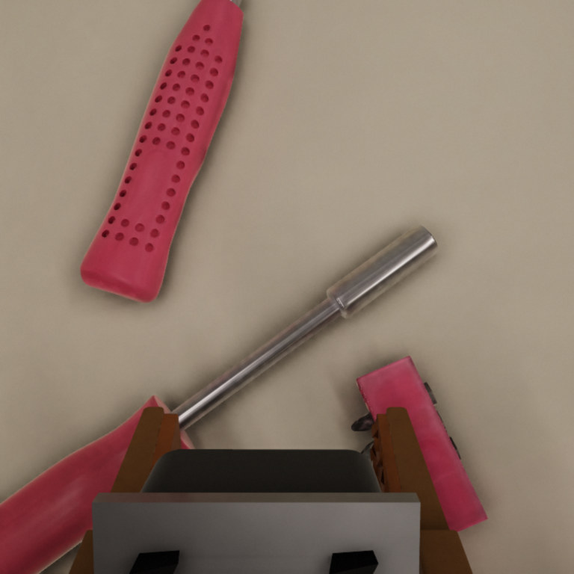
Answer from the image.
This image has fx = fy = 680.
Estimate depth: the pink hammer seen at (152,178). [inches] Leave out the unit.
8.0
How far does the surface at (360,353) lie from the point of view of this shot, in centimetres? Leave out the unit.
19.6
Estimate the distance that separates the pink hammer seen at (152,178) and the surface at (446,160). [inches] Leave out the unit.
3.5
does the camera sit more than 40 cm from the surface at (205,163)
no
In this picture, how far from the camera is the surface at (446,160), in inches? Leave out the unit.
8.2
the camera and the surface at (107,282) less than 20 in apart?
yes
